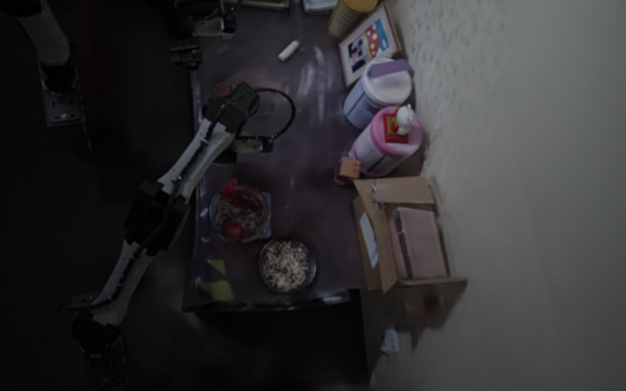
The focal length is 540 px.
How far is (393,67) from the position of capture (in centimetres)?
138.3

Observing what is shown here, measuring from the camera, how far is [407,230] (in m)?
1.214

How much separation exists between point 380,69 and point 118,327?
86.1 centimetres

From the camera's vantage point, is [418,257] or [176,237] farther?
[418,257]

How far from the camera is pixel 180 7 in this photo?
104.1 cm

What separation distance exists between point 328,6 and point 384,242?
2.458 ft

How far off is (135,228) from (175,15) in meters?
0.422

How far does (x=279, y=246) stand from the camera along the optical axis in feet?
4.390

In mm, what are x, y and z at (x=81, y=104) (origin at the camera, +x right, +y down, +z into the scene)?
(-565, -222, 1314)

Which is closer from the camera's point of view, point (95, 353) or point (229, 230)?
point (95, 353)

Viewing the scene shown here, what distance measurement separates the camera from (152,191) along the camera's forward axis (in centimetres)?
92.2

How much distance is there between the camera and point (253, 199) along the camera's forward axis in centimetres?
131.7

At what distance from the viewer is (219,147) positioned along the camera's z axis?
1.008m

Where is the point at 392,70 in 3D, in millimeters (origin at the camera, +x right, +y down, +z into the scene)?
(203, -320, 1380)

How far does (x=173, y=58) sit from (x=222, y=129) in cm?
24.2

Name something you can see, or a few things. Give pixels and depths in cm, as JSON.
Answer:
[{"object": "pink jar", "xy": [368, 153], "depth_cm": 137.8}, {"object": "cardboard box", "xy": [378, 274], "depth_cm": 130.3}, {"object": "round dish", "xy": [290, 278], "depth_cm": 131.9}]

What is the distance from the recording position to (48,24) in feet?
3.458

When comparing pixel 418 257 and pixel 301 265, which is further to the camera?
pixel 301 265
